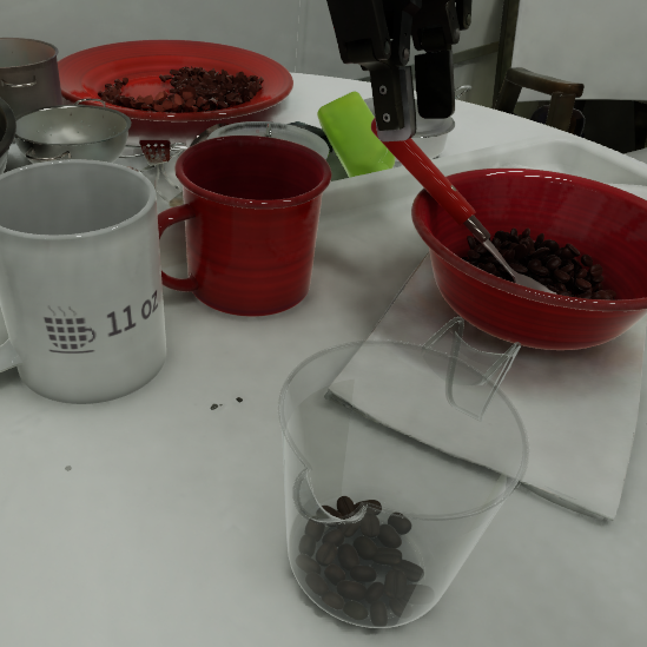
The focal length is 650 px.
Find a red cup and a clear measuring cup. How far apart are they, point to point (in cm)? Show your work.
Red cup: at (231, 258), depth ≈ 37.0 cm
Clear measuring cup: at (426, 464), depth ≈ 26.7 cm
Offset across the image ≈ 13.4 cm
Depth offset = 37.0 − 26.7 = 10.3 cm
Distance = √(offset across the image² + depth offset²) = √(13.4² + 10.3²) = 16.9 cm
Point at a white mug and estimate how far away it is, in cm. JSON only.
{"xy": [54, 245], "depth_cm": 27.2}
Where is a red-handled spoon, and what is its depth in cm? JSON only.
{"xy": [404, 156], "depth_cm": 39.6}
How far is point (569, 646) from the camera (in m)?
0.25
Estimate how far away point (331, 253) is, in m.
0.46
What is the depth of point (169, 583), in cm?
25.8
